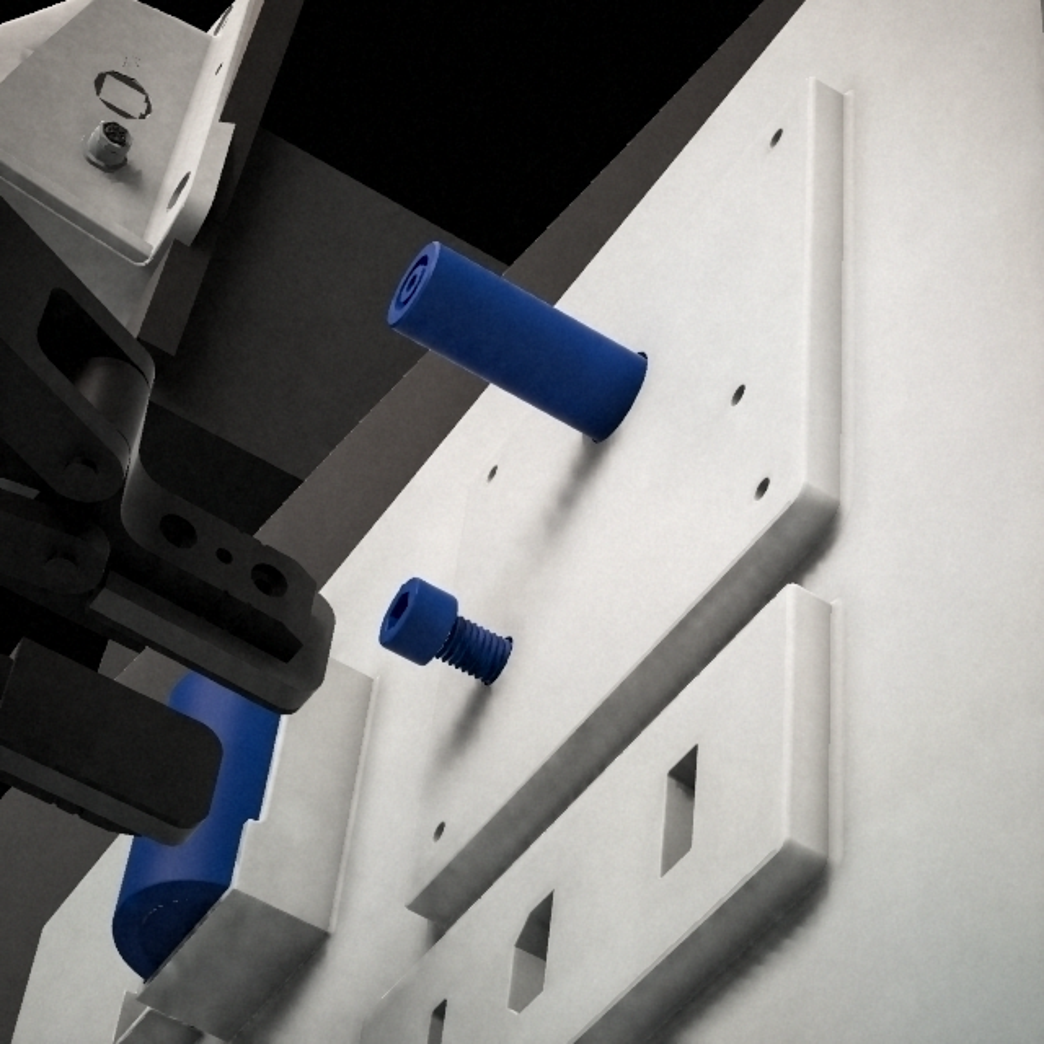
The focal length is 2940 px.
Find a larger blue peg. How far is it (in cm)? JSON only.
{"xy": [447, 287], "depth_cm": 48.0}
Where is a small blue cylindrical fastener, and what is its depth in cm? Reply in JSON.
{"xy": [423, 633], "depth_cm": 47.9}
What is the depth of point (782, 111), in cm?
49.3
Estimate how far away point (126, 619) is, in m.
0.438
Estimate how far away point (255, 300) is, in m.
1.049
